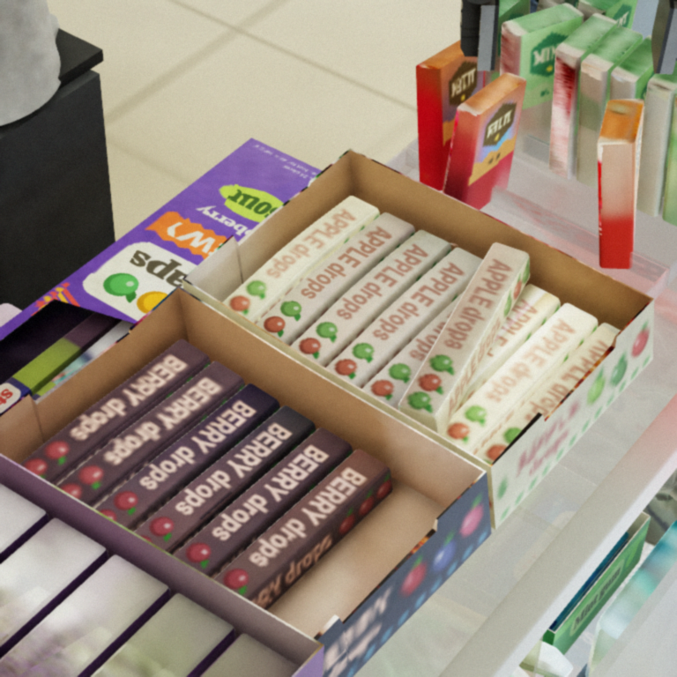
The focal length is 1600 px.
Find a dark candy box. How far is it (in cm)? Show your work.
Pixel: (341, 514)
Edges: (289, 510), (328, 551)
Apparent span = √((328 − 289)² + (551 − 510)²) = 57 px
True span ≈ 2.1 cm
Depth = focal length × true span / apparent span = 1600 × 2.1 / 57 = 58.9 cm
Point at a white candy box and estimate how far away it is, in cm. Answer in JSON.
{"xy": [447, 372], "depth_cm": 60.9}
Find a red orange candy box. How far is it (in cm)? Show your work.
Pixel: (622, 149)
Edges: (610, 268), (622, 99)
Apparent span = √((622 − 610)² + (268 − 99)²) = 169 px
True span ≈ 7.3 cm
Depth = focal length × true span / apparent span = 1600 × 7.3 / 169 = 69.1 cm
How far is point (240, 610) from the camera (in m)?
0.49
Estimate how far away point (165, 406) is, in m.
0.61
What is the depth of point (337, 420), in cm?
61.1
